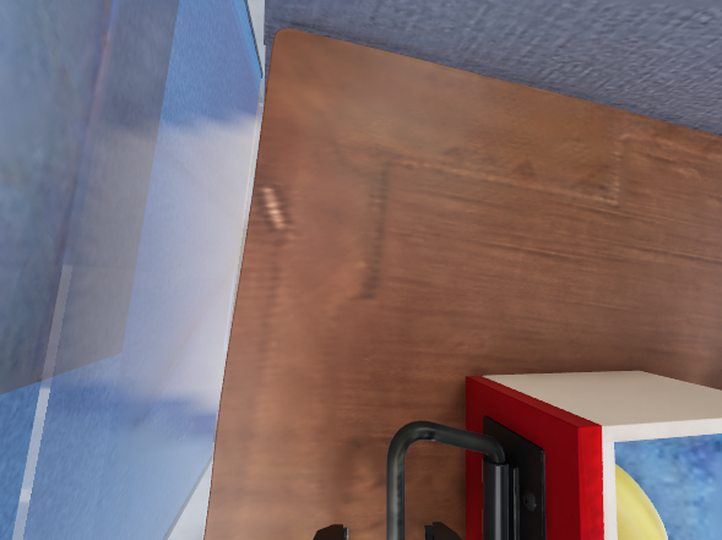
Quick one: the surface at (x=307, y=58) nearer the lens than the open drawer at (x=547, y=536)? No
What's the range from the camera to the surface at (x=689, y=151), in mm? About 282 mm
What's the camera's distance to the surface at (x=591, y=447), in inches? About 6.0 in
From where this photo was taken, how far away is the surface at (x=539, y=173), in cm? About 25.1 cm
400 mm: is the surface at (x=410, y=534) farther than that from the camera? No
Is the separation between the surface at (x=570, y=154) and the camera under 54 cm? Yes
